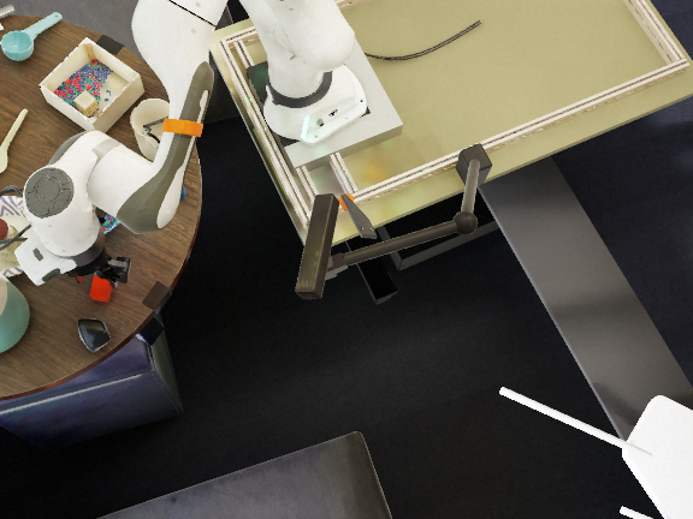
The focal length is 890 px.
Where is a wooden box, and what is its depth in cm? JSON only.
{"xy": [125, 96], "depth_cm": 165.5}
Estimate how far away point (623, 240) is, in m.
2.735
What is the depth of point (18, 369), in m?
1.513
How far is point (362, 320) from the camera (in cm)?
263.2
